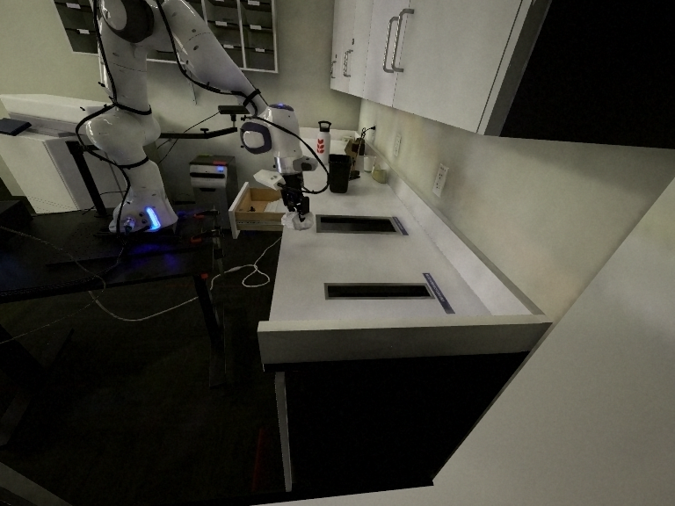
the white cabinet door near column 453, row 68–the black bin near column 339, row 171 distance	37.9 in
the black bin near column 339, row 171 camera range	52.3 in
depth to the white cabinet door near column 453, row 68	15.4 in
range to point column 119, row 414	47.3 in
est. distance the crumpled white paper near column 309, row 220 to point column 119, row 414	51.3 in
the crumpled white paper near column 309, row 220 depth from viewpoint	34.9 in
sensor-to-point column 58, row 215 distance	44.1 in
